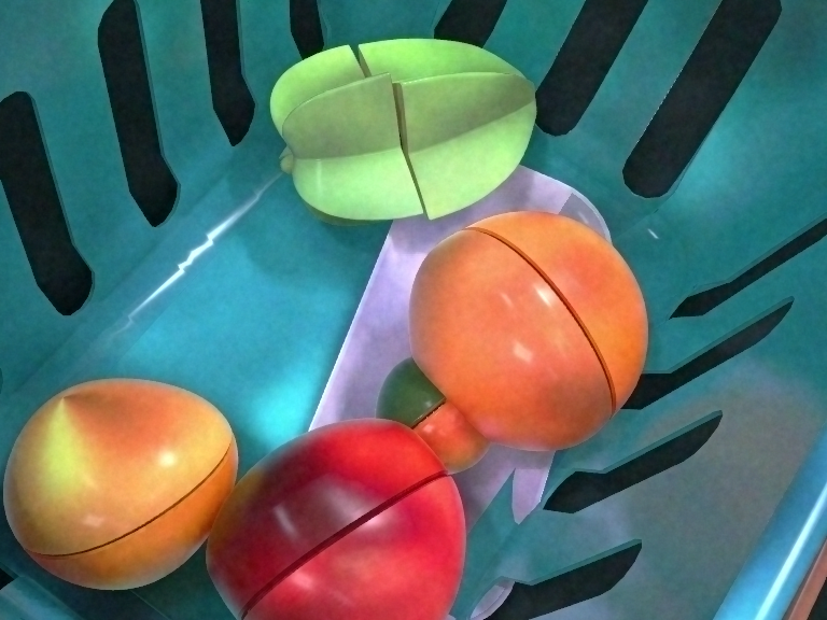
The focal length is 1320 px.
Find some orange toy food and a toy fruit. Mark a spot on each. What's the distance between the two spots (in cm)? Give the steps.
Orange toy food: pixel (520, 329), depth ≈ 28.3 cm
Toy fruit: pixel (102, 442), depth ≈ 26.6 cm
Gap in the image plane ≈ 8.9 cm
Depth gap = 28.3 - 26.6 = 1.7 cm
Straight-line distance = √(gap in the image plane² + depth gap²) = √(8.9² + 1.7²) = 9.1 cm
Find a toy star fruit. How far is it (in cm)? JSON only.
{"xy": [347, 117], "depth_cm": 31.7}
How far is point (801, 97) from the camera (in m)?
0.316
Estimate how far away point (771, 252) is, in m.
0.320
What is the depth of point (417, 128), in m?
0.325
